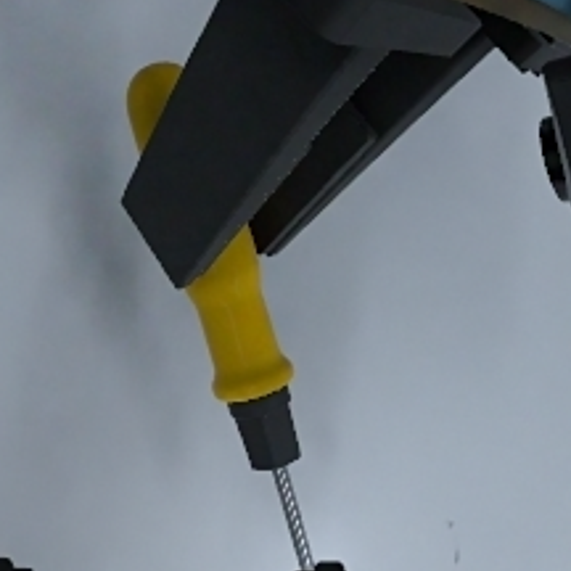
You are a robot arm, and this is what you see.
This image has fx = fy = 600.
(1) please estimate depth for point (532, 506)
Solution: ~24.3 cm
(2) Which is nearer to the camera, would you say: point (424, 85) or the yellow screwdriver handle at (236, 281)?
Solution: Point (424, 85)
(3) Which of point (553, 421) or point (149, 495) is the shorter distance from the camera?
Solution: Point (149, 495)
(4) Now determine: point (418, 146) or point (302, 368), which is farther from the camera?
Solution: Point (418, 146)
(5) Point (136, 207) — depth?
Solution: ~11.7 cm
